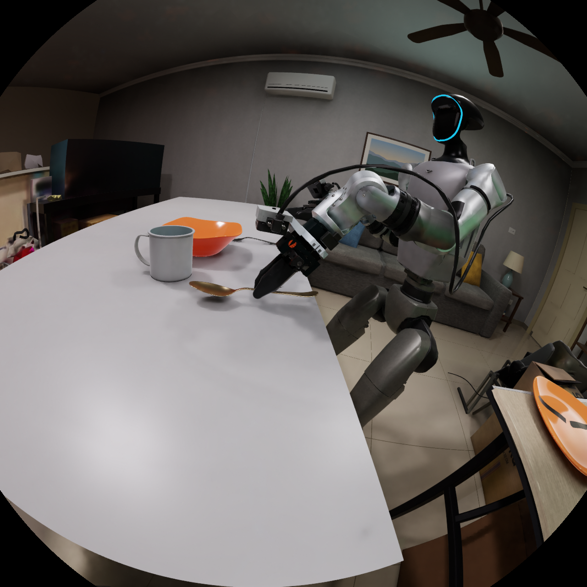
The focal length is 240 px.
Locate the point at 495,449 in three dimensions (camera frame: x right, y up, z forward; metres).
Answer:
(0.338, -0.262, 0.246)

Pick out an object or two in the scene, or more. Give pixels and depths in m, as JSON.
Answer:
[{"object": "grey cup", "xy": [163, 263], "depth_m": 0.366}, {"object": "gold spoon", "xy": [197, 284], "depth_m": 0.351}]

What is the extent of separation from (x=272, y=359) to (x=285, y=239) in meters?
0.165

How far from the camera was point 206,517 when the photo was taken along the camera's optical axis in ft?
0.346

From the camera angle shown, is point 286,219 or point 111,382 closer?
point 111,382

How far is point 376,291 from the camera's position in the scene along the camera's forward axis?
694mm

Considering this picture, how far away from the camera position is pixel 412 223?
0.303 m

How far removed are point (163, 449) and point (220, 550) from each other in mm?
90

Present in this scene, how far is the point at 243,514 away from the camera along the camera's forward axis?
0.114 meters

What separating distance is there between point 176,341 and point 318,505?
22.6 centimetres

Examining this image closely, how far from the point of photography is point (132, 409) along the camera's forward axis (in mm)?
165

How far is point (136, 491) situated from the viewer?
10.4 centimetres

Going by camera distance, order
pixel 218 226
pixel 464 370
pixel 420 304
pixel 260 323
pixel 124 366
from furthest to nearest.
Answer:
pixel 464 370 → pixel 218 226 → pixel 420 304 → pixel 260 323 → pixel 124 366

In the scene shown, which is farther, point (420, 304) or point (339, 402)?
point (420, 304)

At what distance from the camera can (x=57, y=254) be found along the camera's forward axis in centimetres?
39.0

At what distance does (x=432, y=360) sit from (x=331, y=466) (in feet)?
1.473

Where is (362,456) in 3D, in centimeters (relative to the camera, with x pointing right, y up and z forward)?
(6.0, -14.1, 17.1)

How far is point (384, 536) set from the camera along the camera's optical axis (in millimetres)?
103
